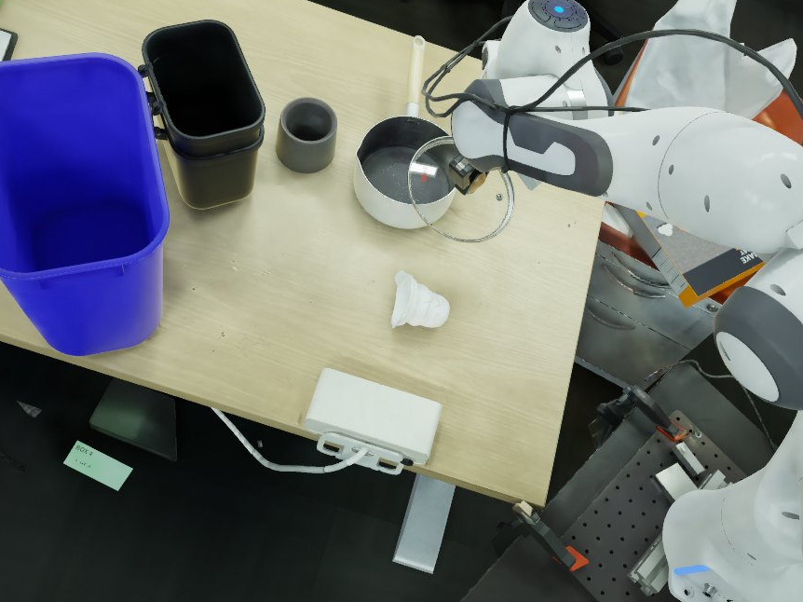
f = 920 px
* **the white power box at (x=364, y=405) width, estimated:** 17 centimetres.
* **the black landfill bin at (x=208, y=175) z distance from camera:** 128 centimetres.
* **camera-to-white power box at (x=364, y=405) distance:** 123 centimetres.
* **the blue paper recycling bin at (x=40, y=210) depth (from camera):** 130 centimetres.
